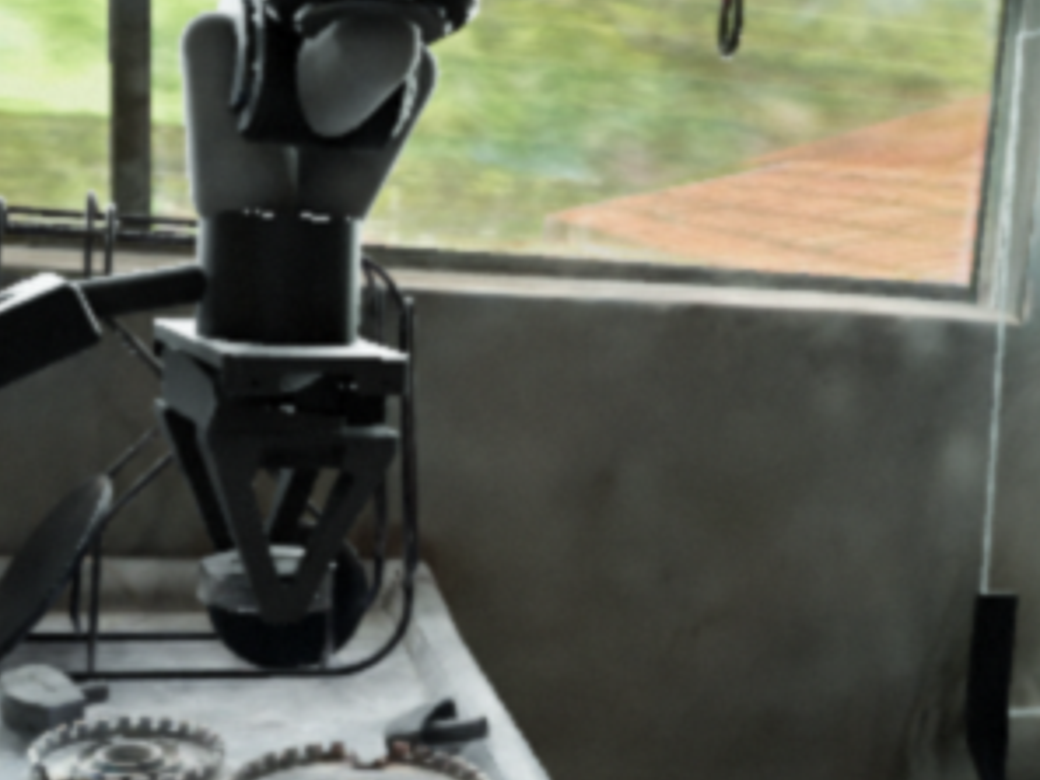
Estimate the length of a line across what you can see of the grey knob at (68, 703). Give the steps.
Real span ≈ 4.0 cm
Edge pixels: (0, 703), (107, 703)
Apparent span = 107 - 0 = 107 px
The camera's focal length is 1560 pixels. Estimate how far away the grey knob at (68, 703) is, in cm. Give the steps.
Distance = focal length · real span / apparent span = 1560 · 4.0 / 107 = 58.3 cm
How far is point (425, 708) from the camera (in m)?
0.596
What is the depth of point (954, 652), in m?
0.950
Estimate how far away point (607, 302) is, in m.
0.841
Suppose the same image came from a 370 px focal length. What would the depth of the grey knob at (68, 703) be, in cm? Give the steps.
Distance = focal length · real span / apparent span = 370 · 4.0 / 107 = 13.8 cm
